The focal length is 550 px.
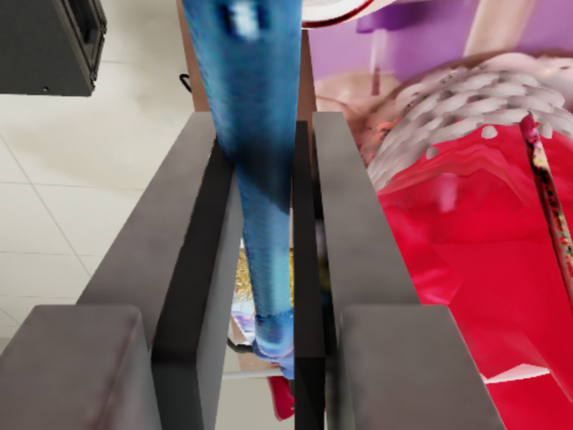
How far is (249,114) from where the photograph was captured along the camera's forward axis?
2.12 inches

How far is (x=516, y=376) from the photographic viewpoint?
1.030 ft

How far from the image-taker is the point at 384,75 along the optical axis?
0.238 metres

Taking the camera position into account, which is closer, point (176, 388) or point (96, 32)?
point (176, 388)

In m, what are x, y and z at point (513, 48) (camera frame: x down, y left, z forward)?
(-0.068, -0.092, 0.223)

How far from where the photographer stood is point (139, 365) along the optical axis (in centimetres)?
3.4

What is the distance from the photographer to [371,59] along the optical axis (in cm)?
22.9

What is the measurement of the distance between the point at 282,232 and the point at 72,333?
0.048 meters

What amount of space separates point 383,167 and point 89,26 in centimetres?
67.6

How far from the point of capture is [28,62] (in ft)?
2.337

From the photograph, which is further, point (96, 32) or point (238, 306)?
point (96, 32)

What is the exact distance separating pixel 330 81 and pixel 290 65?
0.200 meters

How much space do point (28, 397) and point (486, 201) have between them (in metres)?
0.166

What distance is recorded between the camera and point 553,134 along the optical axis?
21.2cm

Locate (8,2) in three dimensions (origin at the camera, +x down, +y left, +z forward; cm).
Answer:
(-24.1, 31.5, 62.5)

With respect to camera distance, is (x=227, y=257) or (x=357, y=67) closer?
(x=227, y=257)

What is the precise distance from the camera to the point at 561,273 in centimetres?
16.1
